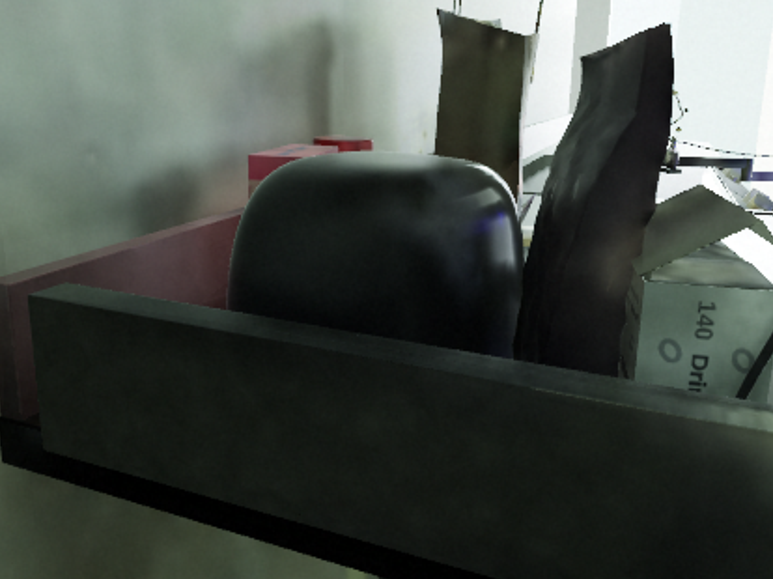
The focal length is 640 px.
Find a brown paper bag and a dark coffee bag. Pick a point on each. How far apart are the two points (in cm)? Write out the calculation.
Brown paper bag: pixel (484, 60), depth ≈ 84.1 cm
Dark coffee bag: pixel (587, 337), depth ≈ 38.8 cm
Offset in the image plane ≈ 27.7 cm
Depth offset = 84.1 - 38.8 = 45.3 cm
Distance = sqrt(offset in the image plane^2 + depth offset^2) = sqrt(27.7^2 + 45.3^2) = 53.1 cm
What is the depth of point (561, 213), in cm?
40.6
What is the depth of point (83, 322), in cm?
39.8
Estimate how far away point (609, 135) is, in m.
0.384
